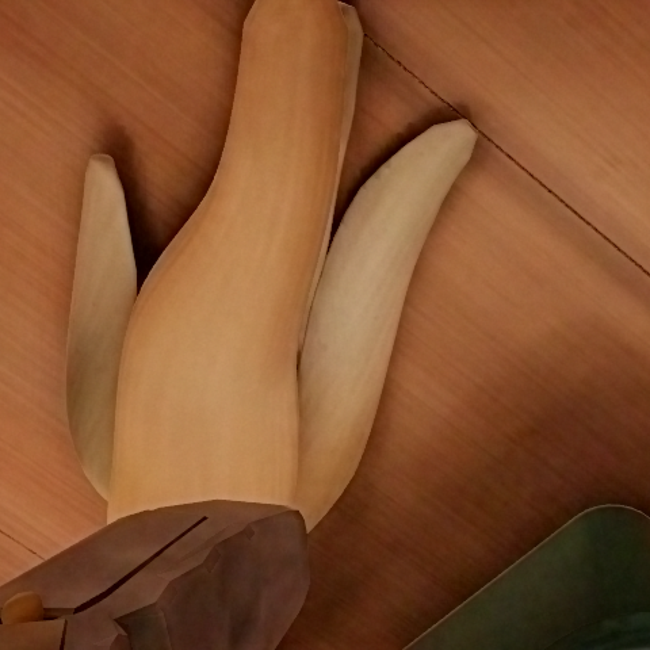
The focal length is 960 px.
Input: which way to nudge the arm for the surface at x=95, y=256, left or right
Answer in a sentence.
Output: The side of the gripper that the surface at x=95, y=256 is on is the left.
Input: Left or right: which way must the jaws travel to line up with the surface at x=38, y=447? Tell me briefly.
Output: The surface at x=38, y=447 lies to the gripper's left.
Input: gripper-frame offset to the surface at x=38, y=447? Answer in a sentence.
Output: It's 9.9 centimeters left, 7.1 centimeters down and 10.9 centimeters forward in the gripper's frame.
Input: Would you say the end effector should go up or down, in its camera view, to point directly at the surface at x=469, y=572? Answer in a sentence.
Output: In the camera picture, the vertical way to aim at the surface at x=469, y=572 is down.
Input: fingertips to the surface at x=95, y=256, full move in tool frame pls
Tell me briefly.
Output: Go 7.3 centimeters left, 1.7 centimeters down and 9.9 centimeters forward.
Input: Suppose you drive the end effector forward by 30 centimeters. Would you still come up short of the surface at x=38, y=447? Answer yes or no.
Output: no
